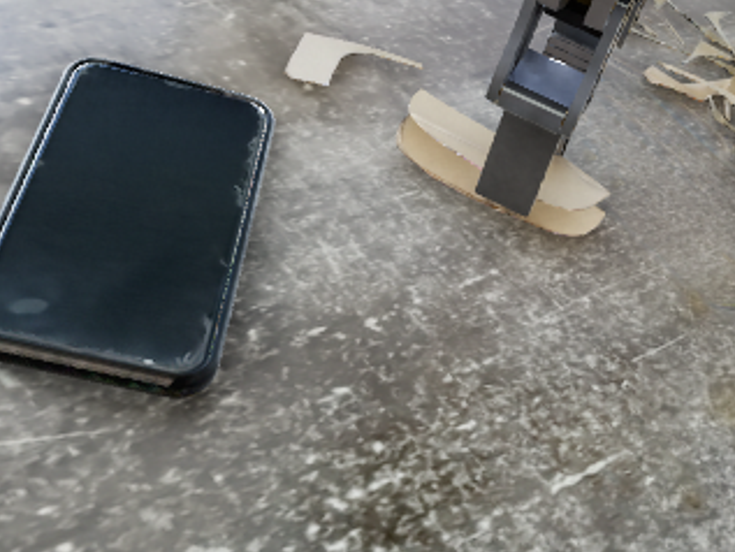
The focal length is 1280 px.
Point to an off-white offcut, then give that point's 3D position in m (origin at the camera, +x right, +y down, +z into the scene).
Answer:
[318, 56], at (-0.021, -0.095, 0.564)

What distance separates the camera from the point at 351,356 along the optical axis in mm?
446

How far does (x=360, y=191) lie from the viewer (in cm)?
51.1

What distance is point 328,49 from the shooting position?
569mm

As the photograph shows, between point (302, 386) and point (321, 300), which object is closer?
point (302, 386)

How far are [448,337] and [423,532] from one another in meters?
0.088

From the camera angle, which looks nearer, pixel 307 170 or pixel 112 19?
pixel 307 170

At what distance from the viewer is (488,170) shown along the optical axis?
49.7cm

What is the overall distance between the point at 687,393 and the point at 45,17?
30.0 centimetres

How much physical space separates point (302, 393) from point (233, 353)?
2.7 centimetres

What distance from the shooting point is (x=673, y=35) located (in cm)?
66.6

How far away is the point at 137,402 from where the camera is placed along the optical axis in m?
0.410

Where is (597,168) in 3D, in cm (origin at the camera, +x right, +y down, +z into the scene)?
(10.2, -4.8, 56.2)

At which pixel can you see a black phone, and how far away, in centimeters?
(110, 267), 43.4 centimeters

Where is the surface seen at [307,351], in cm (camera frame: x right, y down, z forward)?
(-2.0, 2.6, 44.2)

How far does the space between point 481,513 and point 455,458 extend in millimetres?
23

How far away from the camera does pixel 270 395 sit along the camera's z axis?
424 mm

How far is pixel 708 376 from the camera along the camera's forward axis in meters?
0.481
